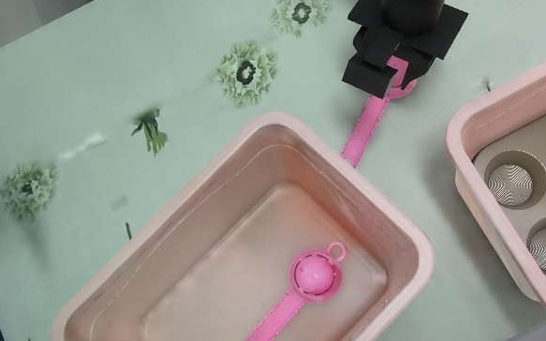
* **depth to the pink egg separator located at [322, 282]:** 733 mm
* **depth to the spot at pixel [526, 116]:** 717 mm
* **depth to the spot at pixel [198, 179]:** 629 mm
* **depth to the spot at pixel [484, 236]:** 753 mm
